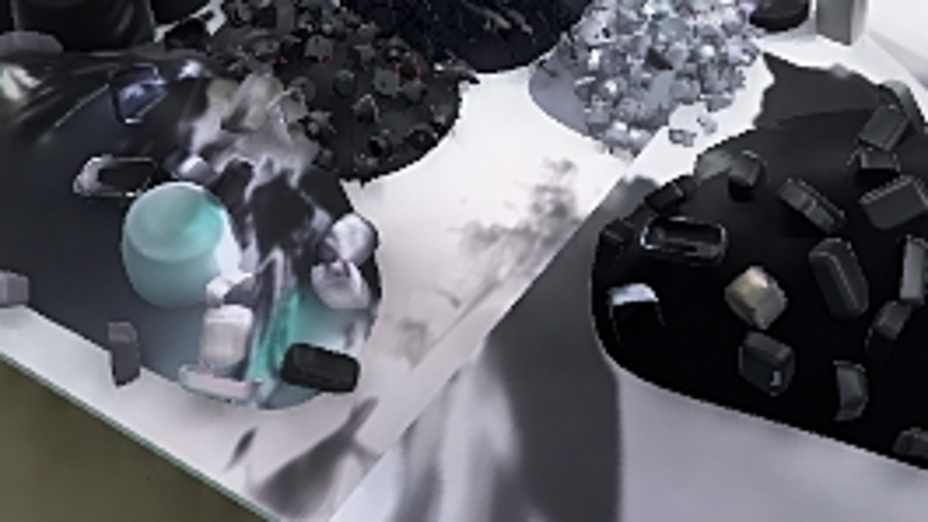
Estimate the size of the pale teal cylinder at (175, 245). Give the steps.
True size ~ 13.9 cm
Edge pixels: (133, 288), (220, 201)
Apparent size = sqrt((220 - 133)**2 + (288 - 201)**2) = 123 px
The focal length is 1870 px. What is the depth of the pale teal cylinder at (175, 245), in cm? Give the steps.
Distance from the camera = focal length * true size / apparent size = 1870 * 13.9 / 123 = 211.3 cm
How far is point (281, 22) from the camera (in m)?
2.389
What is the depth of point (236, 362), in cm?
203.7
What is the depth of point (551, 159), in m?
2.221
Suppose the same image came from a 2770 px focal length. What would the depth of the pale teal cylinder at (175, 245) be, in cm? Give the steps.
Distance from the camera = focal length * true size / apparent size = 2770 * 13.9 / 123 = 313.0 cm
